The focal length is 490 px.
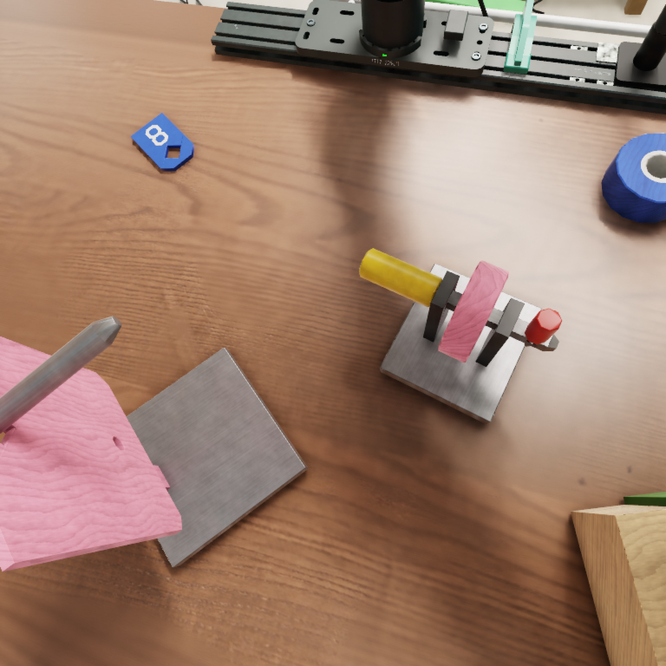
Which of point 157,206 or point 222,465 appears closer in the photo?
point 222,465

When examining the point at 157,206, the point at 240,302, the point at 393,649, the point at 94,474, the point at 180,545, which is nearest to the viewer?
the point at 94,474

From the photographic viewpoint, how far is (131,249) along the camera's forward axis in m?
0.501

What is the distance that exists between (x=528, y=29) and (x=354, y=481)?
0.473 metres

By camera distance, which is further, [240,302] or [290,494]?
[240,302]

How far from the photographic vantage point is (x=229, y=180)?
0.515 m

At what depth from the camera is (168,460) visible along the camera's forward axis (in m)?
0.415

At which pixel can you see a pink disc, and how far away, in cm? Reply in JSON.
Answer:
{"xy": [461, 332], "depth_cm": 33.2}

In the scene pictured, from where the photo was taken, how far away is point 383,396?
427 millimetres

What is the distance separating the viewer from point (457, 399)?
405mm

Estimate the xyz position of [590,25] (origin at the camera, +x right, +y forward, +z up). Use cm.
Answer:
(28.6, 54.7, 34.2)

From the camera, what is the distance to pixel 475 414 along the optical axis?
1.313 ft

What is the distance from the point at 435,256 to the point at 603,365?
0.172 m

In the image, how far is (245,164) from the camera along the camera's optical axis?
1.703 ft

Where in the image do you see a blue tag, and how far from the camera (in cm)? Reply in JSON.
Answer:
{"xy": [149, 142], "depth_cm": 53.4}

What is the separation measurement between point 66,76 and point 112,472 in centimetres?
53.1

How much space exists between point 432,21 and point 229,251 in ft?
1.053

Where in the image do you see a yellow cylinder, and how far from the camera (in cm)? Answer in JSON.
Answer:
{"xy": [382, 264], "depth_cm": 36.4}

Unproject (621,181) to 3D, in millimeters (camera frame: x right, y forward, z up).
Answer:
(252, 430, 132)

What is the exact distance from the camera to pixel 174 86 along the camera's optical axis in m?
0.563
